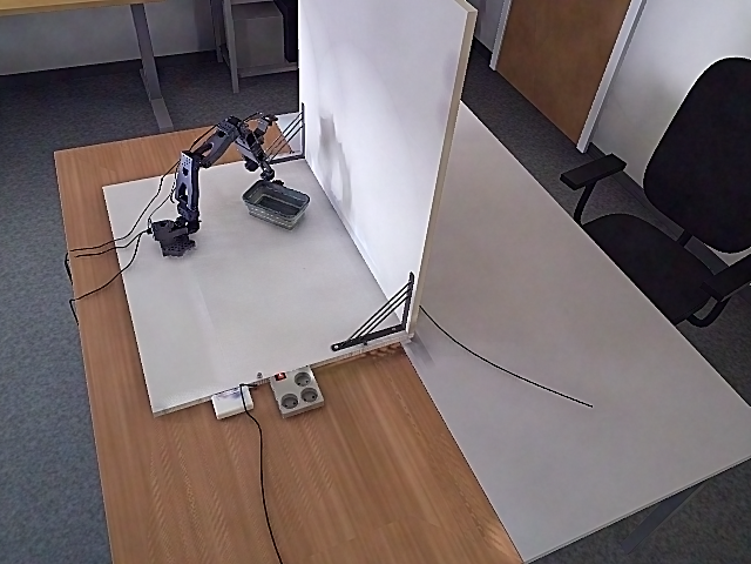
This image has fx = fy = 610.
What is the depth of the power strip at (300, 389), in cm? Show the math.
True size ≈ 9.6 cm
Edge pixels: (275, 398), (317, 384)
Size in the image = √((317 − 275)² + (398 − 384)²) = 44 px
Depth = focal length × true size / size in the image = 610 × 9.6 / 44 = 133.1 cm
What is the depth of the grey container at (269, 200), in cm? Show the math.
True size ≈ 17.8 cm
Edge pixels: (244, 192), (305, 214)
Size in the image = √((305 − 244)² + (214 − 192)²) = 65 px
Depth = focal length × true size / size in the image = 610 × 17.8 / 65 = 167.0 cm
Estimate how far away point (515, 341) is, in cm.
151.8
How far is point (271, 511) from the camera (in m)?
1.18
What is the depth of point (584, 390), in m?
1.43
